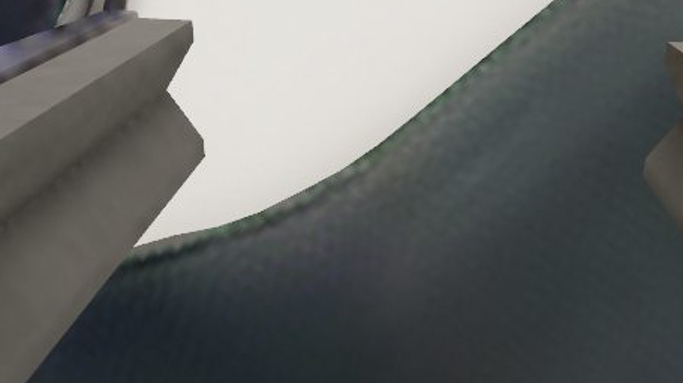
How far off is the spot at x=520, y=249 from the hand's fingertips in cm? A rough figure will do.
~7 cm.
